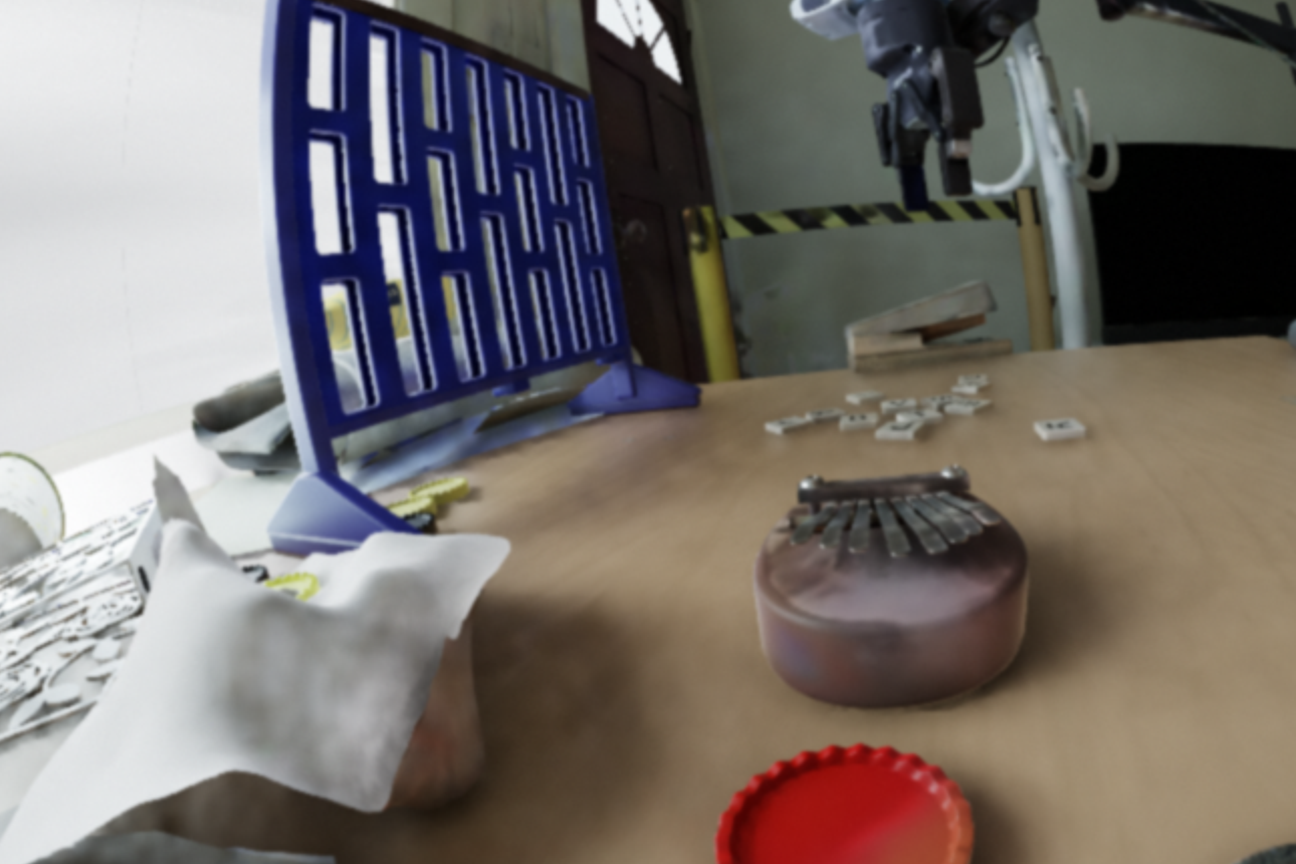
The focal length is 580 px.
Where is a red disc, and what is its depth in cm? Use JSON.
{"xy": [800, 832], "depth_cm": 5.9}
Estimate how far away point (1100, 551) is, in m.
0.117
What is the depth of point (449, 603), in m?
0.101
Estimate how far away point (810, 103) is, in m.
1.857
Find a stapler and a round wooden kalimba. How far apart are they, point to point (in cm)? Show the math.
Stapler: pixel (943, 314), depth ≈ 43.7 cm
Round wooden kalimba: pixel (899, 617), depth ≈ 8.1 cm
Difference across the image ≈ 19.2 cm
Depth difference = 43.7 − 8.1 = 35.6 cm
Distance = √(difference across the image² + depth difference²) = √(19.2² + 35.6²) = 40.4 cm
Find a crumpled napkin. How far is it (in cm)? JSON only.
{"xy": [378, 698], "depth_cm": 8.1}
